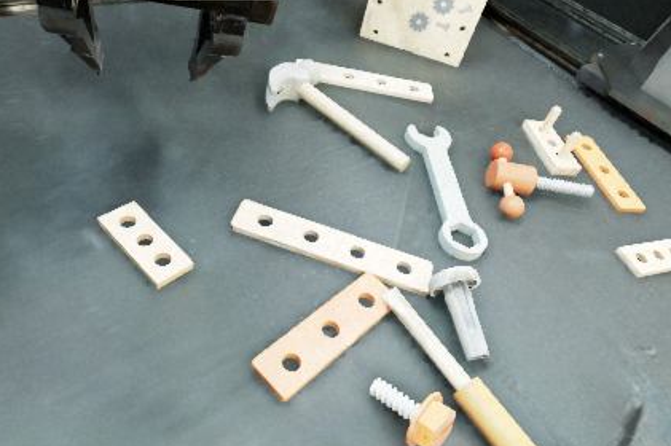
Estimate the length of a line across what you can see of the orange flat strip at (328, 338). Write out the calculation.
Actual span ≈ 3.1 cm
Edges: (309, 316), (341, 353)
Apparent span = √((341 - 309)² + (353 - 316)²) = 49 px
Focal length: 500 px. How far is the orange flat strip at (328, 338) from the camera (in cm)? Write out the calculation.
Depth = focal length × actual span / apparent span = 500 × 3.1 / 49 = 31.6 cm
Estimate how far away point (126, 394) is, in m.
0.27
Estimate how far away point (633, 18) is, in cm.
78.7
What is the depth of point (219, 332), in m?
0.31
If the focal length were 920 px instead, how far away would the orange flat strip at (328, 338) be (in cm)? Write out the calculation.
Depth = focal length × actual span / apparent span = 920 × 3.1 / 49 = 58.2 cm
